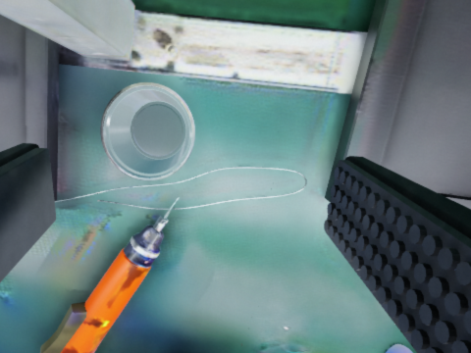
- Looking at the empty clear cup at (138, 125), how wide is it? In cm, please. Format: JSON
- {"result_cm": 6.7}
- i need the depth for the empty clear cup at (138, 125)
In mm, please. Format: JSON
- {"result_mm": 305}
